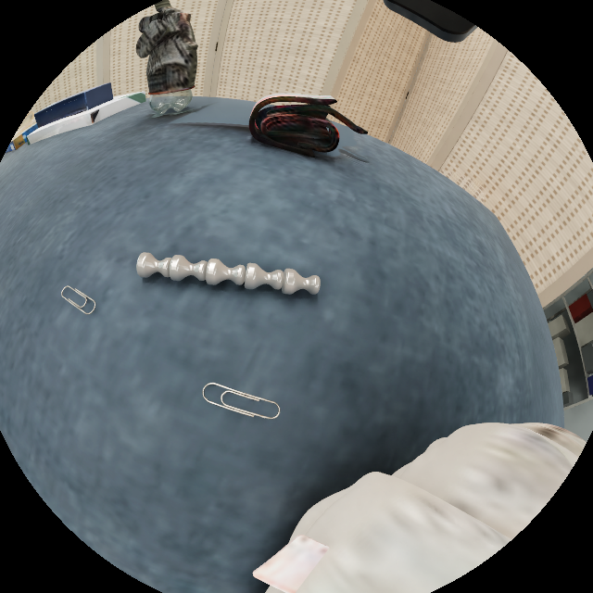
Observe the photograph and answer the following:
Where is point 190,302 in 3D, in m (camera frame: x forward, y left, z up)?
(0.085, 0.044, -0.002)

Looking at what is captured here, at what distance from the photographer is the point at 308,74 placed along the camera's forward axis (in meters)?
0.475

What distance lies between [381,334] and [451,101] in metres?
0.805

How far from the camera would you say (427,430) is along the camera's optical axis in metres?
0.079

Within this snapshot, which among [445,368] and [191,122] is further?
[191,122]

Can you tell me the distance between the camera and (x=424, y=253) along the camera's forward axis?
14.6 centimetres

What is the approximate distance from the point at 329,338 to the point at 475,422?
10.6cm

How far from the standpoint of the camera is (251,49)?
434mm

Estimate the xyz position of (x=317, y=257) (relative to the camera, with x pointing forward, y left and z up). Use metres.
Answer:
(0.114, -0.011, 0.020)

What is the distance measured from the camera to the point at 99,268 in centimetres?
7.9

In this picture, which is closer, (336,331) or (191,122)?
(336,331)

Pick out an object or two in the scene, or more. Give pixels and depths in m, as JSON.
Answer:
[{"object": "plastic bottle", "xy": [179, 102], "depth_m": 0.186}, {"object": "beaded rod", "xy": [215, 273], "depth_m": 0.084}]

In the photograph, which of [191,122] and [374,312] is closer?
[374,312]

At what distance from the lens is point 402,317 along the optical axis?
10.9 centimetres

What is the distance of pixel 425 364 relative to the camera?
0.097 metres

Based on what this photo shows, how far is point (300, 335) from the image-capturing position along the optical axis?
0.295 feet

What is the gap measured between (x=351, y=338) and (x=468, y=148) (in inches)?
25.90

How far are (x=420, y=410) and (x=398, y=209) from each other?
0.156 m
